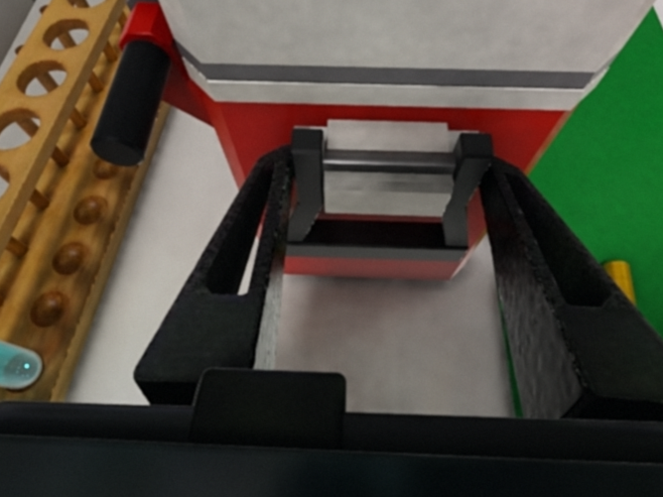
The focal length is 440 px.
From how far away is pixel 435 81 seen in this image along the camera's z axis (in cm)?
10.7

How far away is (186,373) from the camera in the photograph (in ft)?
0.217

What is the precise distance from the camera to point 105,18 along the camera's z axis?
0.211 meters

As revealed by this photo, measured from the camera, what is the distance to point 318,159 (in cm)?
11.0

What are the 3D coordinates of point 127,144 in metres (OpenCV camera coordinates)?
(-0.046, -0.024, 0.098)

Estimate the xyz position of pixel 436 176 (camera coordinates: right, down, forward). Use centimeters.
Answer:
(2.8, -2.0, 11.5)

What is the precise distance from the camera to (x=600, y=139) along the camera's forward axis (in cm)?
27.7

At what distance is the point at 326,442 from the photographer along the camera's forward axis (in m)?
0.053

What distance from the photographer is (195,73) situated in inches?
4.50

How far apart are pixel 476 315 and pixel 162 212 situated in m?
0.190

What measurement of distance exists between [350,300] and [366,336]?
0.021 m

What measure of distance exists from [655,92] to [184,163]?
0.319 metres

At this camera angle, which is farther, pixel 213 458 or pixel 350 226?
pixel 350 226

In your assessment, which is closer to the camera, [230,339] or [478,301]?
[230,339]

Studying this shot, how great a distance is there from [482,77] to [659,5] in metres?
0.350

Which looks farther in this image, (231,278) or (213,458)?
(231,278)

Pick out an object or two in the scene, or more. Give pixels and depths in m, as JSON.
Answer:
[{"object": "hinge rod", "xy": [130, 82], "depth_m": 0.103}, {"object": "handle", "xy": [465, 172], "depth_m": 0.113}]

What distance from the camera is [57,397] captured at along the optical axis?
0.219 meters
